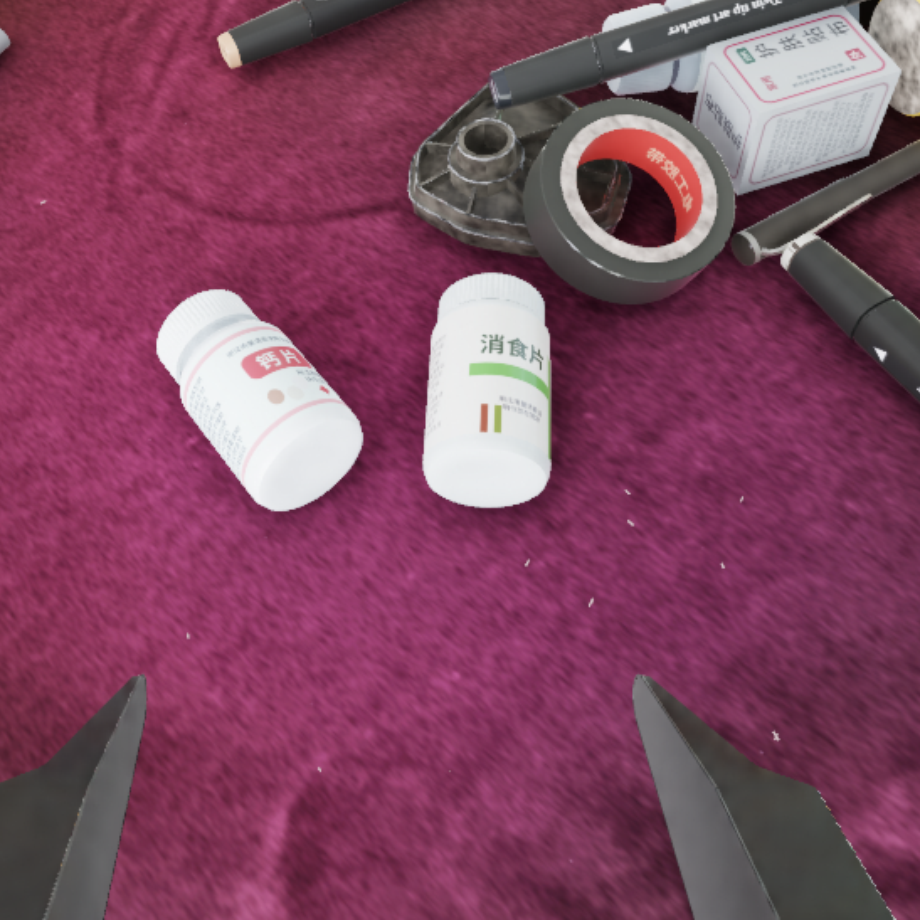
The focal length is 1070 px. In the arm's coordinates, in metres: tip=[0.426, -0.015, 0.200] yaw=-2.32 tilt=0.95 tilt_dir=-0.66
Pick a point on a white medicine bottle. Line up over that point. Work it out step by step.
White medicine bottle: pixel (510, 347)
Going straight down, the gripper lands at: (427, 823)
Gap right in the image ≈ 0.029 m
Gap up in the image ≈ 0.114 m
Image right, in the arm's axes = (cos(yaw), sin(yaw)) = (cos(-2.32), sin(-2.32)) = (-0.681, -0.732)
Image up, in the arm's axes = (-sin(yaw), cos(yaw)) = (0.732, -0.681)
Move = gap right × image right + gap up × image up = 0.029 × (-0.681, -0.732) + 0.114 × (0.732, -0.681) = (0.064, -0.099) m
Target = tip + move = (0.426, -0.015) + (0.064, -0.099) = (0.490, -0.114) m
Length of the move = √(0.064² + (-0.099)²) = 0.118 m
Lined up to begin with (within 0.02 m)? 0.118 ≥ 0.02, so no
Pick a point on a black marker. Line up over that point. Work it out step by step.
Black marker: pixel (730, 14)
Going straight down, the gripper lands at: (427, 823)
Gap right in the image ≈ 0.107 m
Gap up in the image ≈ 0.232 m
Image right, in the arm's axes = (cos(yaw), sin(yaw)) = (cos(-2.32), sin(-2.32)) = (-0.681, -0.732)
Image up, in the arm's axes = (-sin(yaw), cos(yaw)) = (0.732, -0.681)
Move = gap right × image right + gap up × image up = 0.107 × (-0.681, -0.732) + 0.232 × (0.732, -0.681) = (0.097, -0.236) m
Target = tip + move = (0.426, -0.015) + (0.097, -0.236) = (0.523, -0.251) m
Length of the move = √(0.097² + (-0.236)²) = 0.255 m
Lined up to begin with (within 0.02 m)? 0.255 ≥ 0.02, so no
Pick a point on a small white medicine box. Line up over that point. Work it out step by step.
Small white medicine box: pixel (762, 118)
Going straight down, the gripper lands at: (427, 823)
Gap right in the image ≈ 0.111 m
Gap up in the image ≈ 0.193 m
Image right, in the arm's axes = (cos(yaw), sin(yaw)) = (cos(-2.32), sin(-2.32)) = (-0.681, -0.732)
Image up, in the arm's axes = (-sin(yaw), cos(yaw)) = (0.732, -0.681)
Move = gap right × image right + gap up × image up = 0.111 × (-0.681, -0.732) + 0.193 × (0.732, -0.681) = (0.066, -0.213) m
Target = tip + move = (0.426, -0.015) + (0.066, -0.213) = (0.492, -0.228) m
Length of the move = √(0.066² + (-0.213)²) = 0.223 m
Lined up to begin with (within 0.02 m)? 0.223 ≥ 0.02, so no
